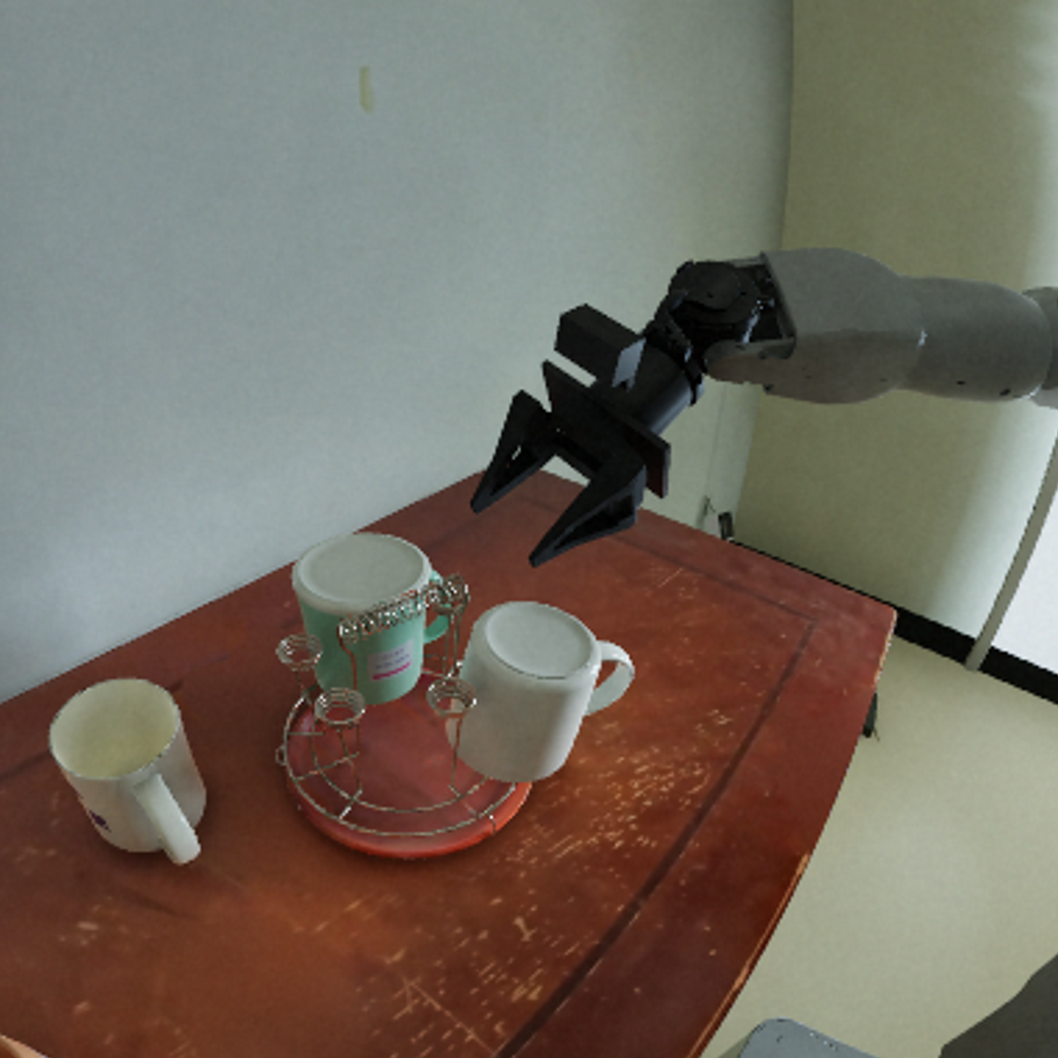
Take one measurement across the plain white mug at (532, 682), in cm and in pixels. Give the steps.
Actual span ≈ 12.3 cm
Endpoints: (474, 771), (576, 618)
Span in pixels = sqrt((576 - 474)^2 + (771 - 618)^2) = 184 px
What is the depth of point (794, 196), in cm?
157.8
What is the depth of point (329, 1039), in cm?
27.2
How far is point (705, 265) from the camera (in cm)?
42.6
